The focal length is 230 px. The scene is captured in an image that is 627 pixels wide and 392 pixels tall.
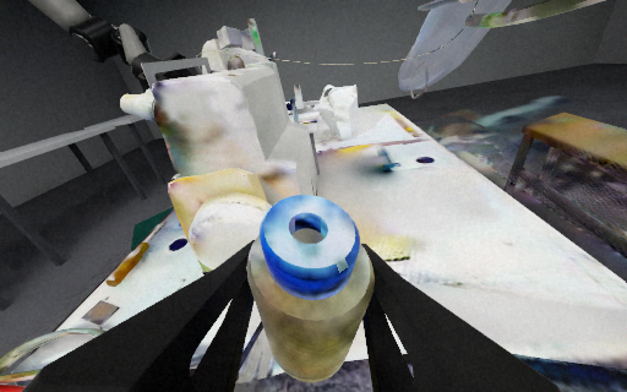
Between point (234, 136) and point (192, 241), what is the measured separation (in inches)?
4.22

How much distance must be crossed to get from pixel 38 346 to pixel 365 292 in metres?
0.345

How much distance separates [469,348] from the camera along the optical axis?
4.9 cm

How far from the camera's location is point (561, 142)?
1.074 m

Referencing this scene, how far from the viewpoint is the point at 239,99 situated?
8.29 inches

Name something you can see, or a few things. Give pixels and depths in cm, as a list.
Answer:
- amber handled screwdriver (113, 278): 29.0 cm
- overlock sewing machine (211, 134): 23.0 cm
- beige thread cone (330, 286): 7.0 cm

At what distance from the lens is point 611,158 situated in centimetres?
88.8

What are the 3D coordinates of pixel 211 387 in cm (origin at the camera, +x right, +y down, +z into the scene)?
(-3.5, 6.5, 8.0)

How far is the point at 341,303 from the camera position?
7.6cm

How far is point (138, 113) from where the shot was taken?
23.0 centimetres

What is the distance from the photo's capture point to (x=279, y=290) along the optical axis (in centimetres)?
8.0

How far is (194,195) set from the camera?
0.242 meters

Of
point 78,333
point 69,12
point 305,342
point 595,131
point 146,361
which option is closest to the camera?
point 146,361

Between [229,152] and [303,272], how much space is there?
203 millimetres

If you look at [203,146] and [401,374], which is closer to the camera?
[401,374]

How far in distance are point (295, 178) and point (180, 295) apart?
190mm

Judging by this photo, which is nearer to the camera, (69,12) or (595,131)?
(69,12)

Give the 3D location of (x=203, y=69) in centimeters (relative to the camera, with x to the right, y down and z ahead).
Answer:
(-16.3, -18.8, 34.8)
